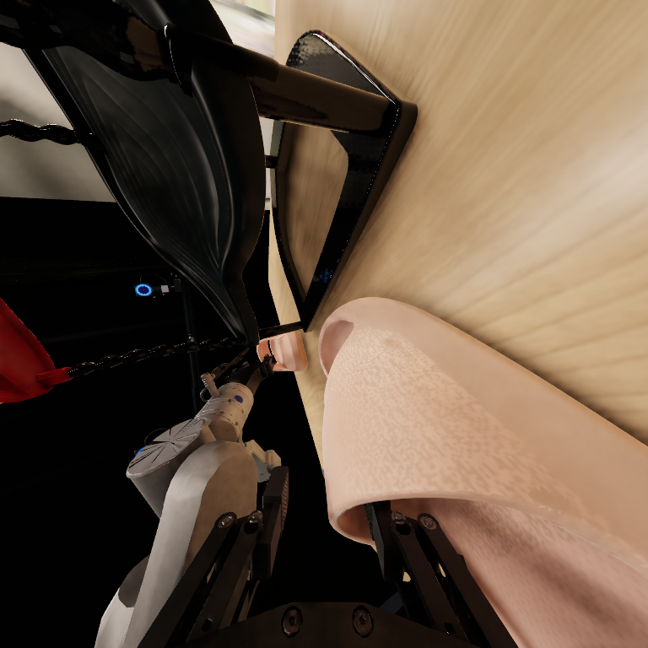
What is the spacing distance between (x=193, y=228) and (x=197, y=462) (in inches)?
7.60

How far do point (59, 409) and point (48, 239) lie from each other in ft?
2.99

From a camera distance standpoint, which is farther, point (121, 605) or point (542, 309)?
point (121, 605)

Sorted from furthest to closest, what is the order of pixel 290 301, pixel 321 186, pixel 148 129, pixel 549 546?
pixel 290 301 > pixel 321 186 > pixel 148 129 > pixel 549 546

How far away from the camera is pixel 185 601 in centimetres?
5.1

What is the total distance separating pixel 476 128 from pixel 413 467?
12.7cm

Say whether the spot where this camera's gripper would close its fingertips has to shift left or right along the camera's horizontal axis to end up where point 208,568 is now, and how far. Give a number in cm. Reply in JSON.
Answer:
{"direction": "left", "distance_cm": 3.5}

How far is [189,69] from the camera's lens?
0.07m

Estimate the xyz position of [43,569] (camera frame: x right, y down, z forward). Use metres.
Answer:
(-1.207, 1.055, 0.850)

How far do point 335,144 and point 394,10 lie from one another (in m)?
0.07

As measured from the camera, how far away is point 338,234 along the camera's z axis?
0.557 ft

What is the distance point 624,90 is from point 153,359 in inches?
59.03

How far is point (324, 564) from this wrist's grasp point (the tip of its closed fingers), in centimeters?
156.2

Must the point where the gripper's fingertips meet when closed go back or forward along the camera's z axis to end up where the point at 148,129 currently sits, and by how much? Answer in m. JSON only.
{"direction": "forward", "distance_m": 0.031}

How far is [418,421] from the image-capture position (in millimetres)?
68

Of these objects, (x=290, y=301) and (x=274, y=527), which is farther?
(x=290, y=301)

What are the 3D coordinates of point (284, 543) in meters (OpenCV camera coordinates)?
(-0.216, 1.207, 1.085)

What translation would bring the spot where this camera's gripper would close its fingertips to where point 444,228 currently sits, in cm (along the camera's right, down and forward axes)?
(5.8, -12.8, 0.1)

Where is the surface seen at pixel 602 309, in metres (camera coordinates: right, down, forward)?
(0.084, -0.004, 0.060)

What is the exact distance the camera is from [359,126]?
97 millimetres

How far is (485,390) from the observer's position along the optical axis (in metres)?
0.07

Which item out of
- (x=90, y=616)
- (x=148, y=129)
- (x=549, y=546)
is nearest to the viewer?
(x=549, y=546)

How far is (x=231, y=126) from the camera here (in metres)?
0.07

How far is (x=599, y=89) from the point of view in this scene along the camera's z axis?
0.05m

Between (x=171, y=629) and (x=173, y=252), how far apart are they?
0.37m

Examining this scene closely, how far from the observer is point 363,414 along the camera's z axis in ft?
0.27

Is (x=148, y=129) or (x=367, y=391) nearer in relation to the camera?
(x=367, y=391)
